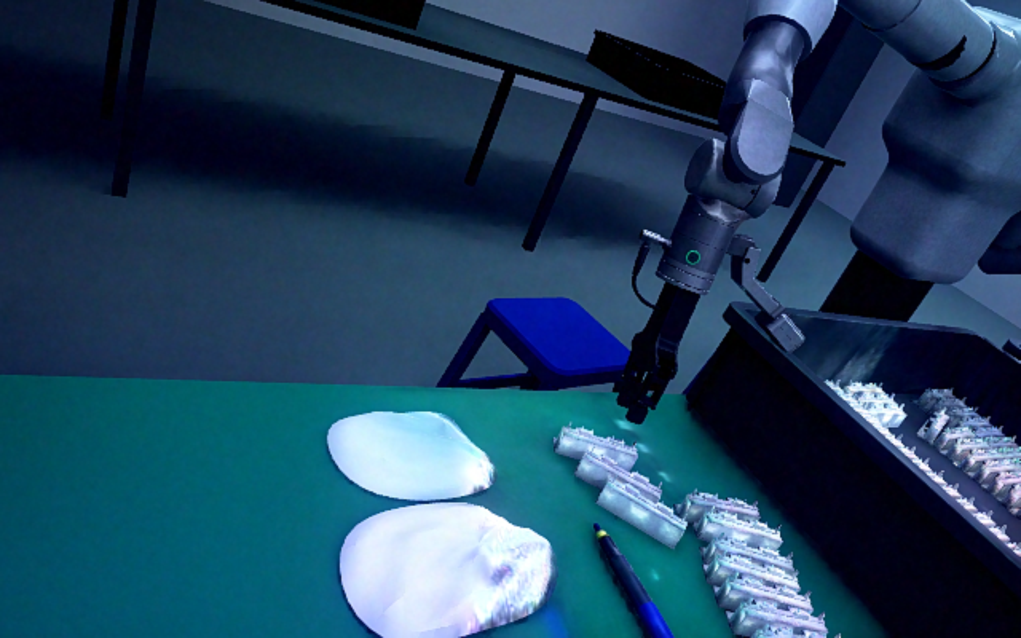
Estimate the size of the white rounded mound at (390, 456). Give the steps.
True size ≈ 15.7 cm
Opposite edges: (331, 456), (489, 456)
Apparent size = 489 - 331 = 158 px
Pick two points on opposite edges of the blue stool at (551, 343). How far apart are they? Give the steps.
True size ≈ 37.4 cm
Opposite edges: (462, 342), (623, 345)
Apparent size = √((623 - 462)² + (345 - 342)²) = 161 px
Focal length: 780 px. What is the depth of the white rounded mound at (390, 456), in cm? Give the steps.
Distance from the camera = focal length × true size / apparent size = 780 × 15.7 / 158 = 77.5 cm
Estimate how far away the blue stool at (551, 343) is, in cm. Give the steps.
Distance from the camera = focal length × true size / apparent size = 780 × 37.4 / 161 = 181.2 cm
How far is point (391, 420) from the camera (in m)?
0.76
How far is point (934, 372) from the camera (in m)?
1.30
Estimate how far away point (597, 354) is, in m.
1.73
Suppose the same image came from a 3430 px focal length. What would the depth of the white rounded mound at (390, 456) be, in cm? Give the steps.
Distance from the camera = focal length × true size / apparent size = 3430 × 15.7 / 158 = 340.8 cm
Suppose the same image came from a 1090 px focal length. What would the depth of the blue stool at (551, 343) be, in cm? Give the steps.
Distance from the camera = focal length × true size / apparent size = 1090 × 37.4 / 161 = 253.2 cm
